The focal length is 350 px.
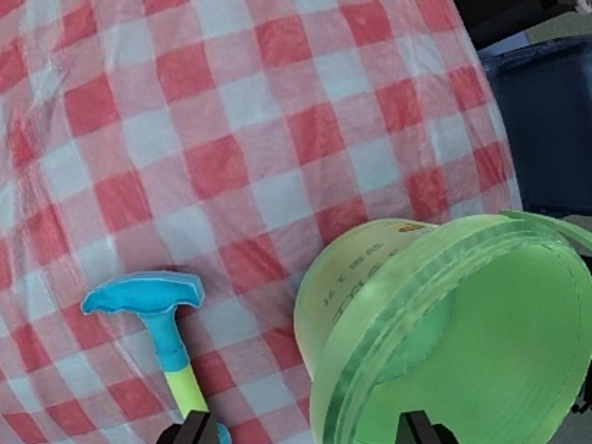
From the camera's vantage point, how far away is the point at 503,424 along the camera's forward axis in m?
0.15

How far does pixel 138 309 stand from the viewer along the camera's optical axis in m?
0.18

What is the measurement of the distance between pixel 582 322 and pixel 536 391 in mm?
51

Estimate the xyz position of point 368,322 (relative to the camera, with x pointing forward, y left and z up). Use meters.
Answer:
(0.101, -0.022, -0.031)

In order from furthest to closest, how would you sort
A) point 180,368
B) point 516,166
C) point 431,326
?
1. point 516,166
2. point 431,326
3. point 180,368

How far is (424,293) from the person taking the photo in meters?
0.10

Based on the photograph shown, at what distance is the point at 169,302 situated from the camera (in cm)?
18.0

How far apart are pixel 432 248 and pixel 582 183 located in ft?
1.14

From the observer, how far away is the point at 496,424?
15.4cm

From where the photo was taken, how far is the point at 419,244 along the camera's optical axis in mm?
114

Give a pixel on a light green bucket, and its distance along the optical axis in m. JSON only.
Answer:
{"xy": [447, 353], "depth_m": 0.223}

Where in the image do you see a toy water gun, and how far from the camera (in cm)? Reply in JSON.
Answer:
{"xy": [130, 294], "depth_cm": 17.8}

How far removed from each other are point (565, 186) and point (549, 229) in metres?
0.32

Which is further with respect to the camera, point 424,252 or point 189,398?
point 189,398

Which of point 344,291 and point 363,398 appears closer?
point 363,398

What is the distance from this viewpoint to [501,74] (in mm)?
365

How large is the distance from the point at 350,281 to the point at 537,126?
1.174 feet

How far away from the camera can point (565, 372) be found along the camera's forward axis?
134 mm

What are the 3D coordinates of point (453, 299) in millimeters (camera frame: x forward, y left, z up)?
(236, -117, -59)
